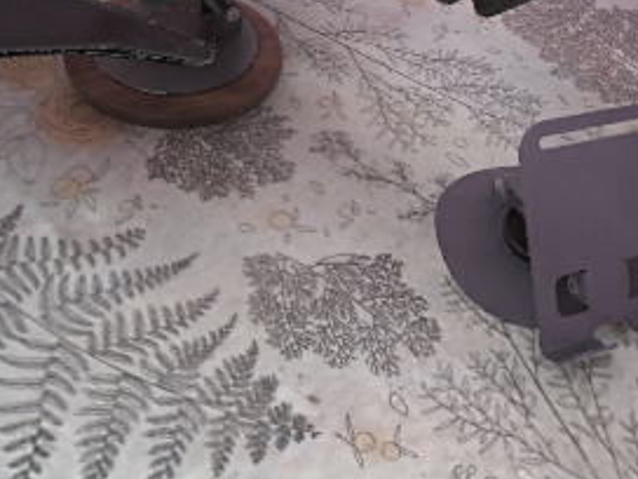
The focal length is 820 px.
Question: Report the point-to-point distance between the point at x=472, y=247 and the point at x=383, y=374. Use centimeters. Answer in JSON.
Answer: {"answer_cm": 6.7}

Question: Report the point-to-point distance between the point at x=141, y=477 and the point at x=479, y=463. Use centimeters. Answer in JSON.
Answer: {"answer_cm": 10.3}

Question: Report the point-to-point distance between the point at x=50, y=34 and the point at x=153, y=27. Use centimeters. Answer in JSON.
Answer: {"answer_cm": 3.0}

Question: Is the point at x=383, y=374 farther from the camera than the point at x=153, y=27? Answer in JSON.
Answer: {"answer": true}

